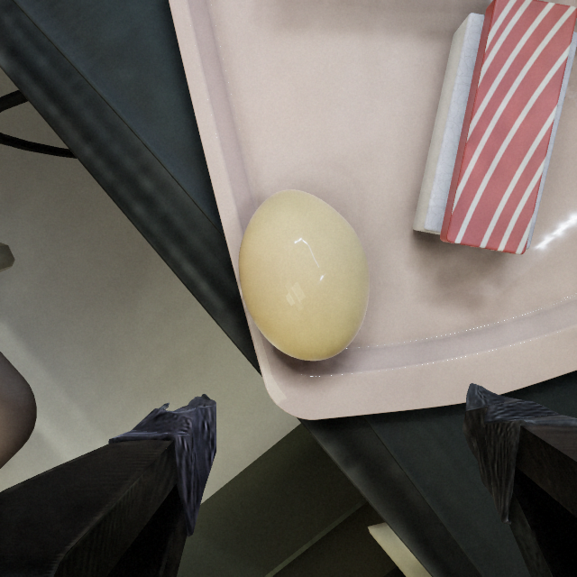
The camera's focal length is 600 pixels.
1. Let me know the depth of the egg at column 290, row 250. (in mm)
It's 179 millimetres away.
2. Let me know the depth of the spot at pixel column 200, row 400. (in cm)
Maybe 14 centimetres.
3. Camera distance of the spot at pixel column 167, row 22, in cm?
22 centimetres, roughly.
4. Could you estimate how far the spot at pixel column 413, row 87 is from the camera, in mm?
It's 214 millimetres away.
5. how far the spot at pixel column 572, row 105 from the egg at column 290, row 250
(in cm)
Just about 12 centimetres.
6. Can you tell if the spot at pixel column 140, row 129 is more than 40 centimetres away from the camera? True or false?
false
